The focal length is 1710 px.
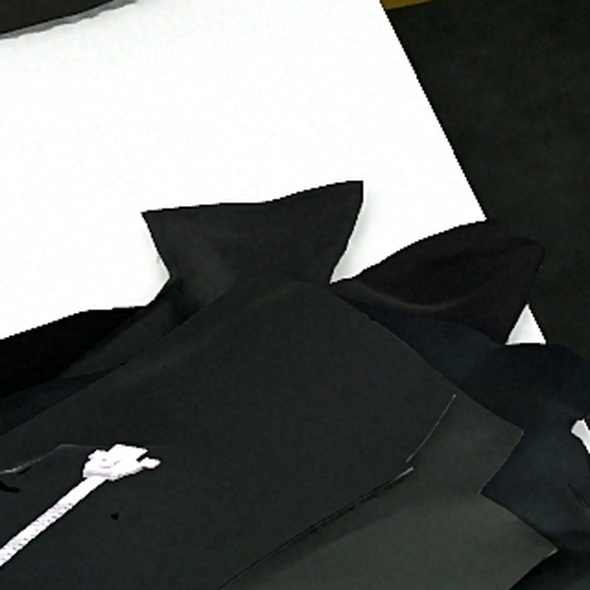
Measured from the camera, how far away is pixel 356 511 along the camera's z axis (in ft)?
1.884

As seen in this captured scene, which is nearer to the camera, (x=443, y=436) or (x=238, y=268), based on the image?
(x=443, y=436)

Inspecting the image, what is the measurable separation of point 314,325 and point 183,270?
0.085 meters

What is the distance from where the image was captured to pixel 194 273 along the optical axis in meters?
0.703

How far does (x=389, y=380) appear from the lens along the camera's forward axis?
623mm

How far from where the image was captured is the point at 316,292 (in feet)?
2.164

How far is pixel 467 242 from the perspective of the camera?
72.2cm

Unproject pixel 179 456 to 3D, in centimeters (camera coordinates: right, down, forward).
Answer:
(-4.0, 5.5, 59.0)

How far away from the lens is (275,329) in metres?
0.644

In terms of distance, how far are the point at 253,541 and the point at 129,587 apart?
1.77 inches

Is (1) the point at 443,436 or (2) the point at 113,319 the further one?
(2) the point at 113,319

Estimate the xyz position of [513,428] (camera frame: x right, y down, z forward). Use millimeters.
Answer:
(79, 48, 620)

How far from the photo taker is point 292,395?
0.614m

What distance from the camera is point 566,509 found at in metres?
0.594

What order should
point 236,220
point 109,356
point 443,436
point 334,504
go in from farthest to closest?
point 236,220 > point 109,356 > point 443,436 > point 334,504

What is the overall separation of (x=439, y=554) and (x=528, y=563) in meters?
0.029

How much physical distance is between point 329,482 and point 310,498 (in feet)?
0.036

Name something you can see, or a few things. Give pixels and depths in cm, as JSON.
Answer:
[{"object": "black zipper panel", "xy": [218, 461], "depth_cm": 58.7}]
